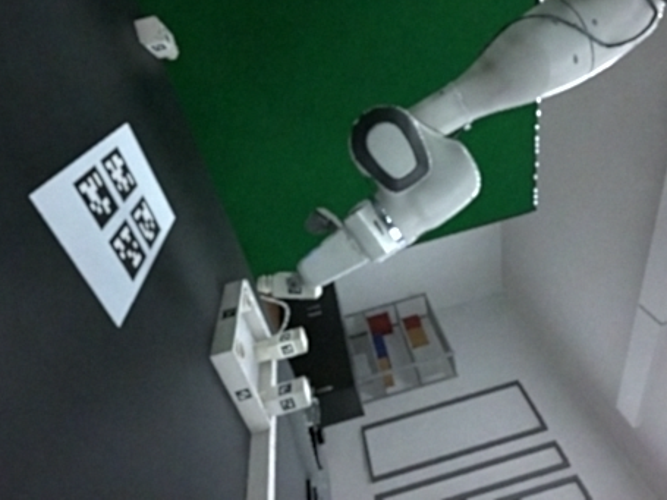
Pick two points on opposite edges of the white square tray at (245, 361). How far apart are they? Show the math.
Real span ~ 19.5 cm
Opposite edges: (221, 305), (272, 424)
Apparent span = sqrt((272 - 221)**2 + (424 - 305)**2) = 129 px
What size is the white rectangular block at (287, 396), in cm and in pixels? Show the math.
Real span ~ 6.8 cm
Opposite edges: (264, 403), (309, 390)
Apparent span = sqrt((309 - 264)**2 + (403 - 390)**2) = 47 px
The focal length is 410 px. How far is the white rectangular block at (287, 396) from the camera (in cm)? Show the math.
Distance from the camera = focal length * real span / apparent span = 410 * 6.8 / 47 = 59.3 cm
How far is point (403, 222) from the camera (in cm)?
52.3
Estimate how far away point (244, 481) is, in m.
0.53
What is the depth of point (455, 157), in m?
0.51
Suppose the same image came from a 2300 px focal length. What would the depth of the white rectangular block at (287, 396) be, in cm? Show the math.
Distance from the camera = focal length * real span / apparent span = 2300 * 6.8 / 47 = 332.8 cm
